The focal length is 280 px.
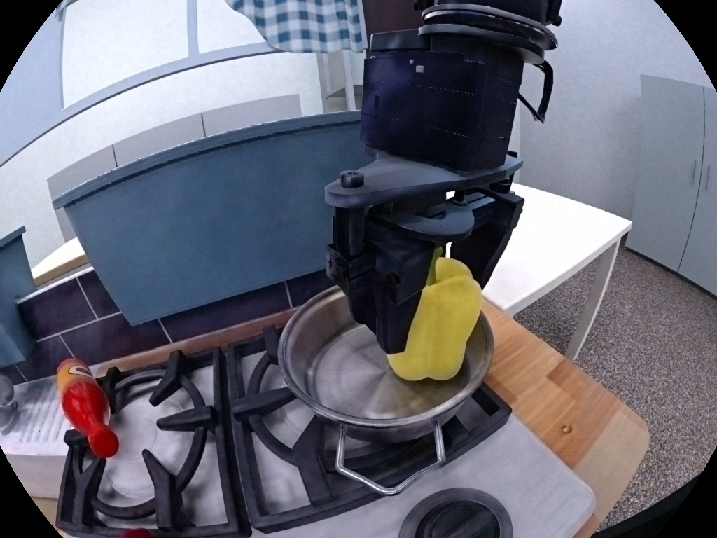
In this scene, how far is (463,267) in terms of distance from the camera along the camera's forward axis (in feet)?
0.39

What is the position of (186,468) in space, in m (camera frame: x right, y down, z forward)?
(-0.084, 0.098, 0.091)

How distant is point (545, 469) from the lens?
0.282ft

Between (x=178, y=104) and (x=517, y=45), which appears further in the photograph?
(x=178, y=104)

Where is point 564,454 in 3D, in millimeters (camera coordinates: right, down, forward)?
(113, 102, 97)

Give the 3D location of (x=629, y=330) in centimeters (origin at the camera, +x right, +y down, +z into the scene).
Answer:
(111.2, 25.5, 72.0)

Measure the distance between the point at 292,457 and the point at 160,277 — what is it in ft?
0.48

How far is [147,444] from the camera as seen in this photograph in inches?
4.11

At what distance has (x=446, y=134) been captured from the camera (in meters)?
0.07

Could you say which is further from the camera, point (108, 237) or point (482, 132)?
point (108, 237)

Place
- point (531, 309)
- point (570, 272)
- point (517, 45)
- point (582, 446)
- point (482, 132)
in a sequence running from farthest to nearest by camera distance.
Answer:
point (531, 309)
point (570, 272)
point (582, 446)
point (482, 132)
point (517, 45)

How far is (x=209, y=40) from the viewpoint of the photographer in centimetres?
103.3

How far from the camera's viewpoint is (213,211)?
0.16 meters

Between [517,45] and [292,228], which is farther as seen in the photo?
[292,228]

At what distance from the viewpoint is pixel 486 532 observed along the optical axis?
0.06 metres

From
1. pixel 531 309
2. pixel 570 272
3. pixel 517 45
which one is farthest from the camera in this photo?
pixel 531 309

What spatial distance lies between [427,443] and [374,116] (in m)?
0.15

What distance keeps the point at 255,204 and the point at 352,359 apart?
0.11 metres

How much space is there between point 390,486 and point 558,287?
4.435 ft

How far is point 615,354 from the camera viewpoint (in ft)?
2.15

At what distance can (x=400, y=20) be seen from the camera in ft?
0.44

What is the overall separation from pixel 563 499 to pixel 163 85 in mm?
1936

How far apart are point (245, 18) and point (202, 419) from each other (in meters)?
1.91
